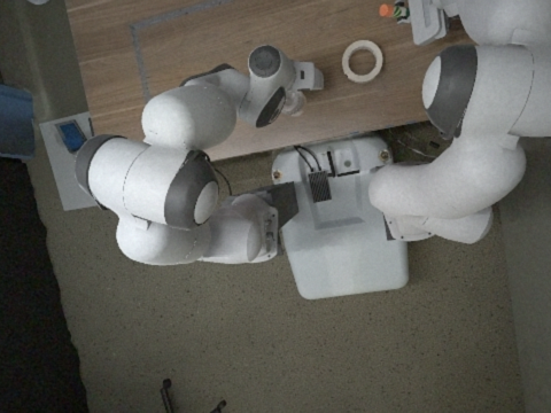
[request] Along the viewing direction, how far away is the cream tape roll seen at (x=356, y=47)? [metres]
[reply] 1.05 m
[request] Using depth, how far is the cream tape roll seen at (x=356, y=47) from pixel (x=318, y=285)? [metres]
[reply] 1.03 m
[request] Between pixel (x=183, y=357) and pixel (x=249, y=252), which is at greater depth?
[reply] pixel (x=183, y=357)
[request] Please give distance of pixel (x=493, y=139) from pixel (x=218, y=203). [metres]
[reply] 1.78 m
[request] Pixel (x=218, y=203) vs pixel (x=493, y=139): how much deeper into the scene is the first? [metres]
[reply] 1.67 m
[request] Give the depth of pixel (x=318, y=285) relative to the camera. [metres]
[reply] 1.69 m
